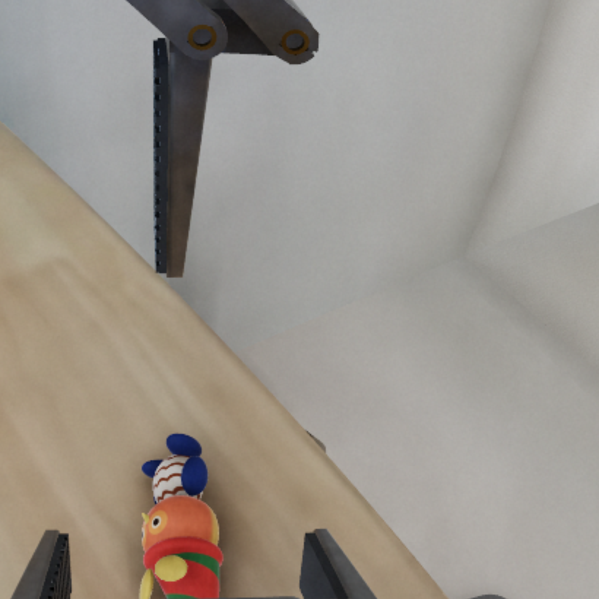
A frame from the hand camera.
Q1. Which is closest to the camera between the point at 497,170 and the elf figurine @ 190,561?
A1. The elf figurine @ 190,561.

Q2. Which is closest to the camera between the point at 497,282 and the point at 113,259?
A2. The point at 113,259.

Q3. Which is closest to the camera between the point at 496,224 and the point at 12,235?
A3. The point at 12,235.

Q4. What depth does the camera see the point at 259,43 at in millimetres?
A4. 133 mm.

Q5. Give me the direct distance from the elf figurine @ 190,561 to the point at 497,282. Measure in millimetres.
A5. 1723 mm.

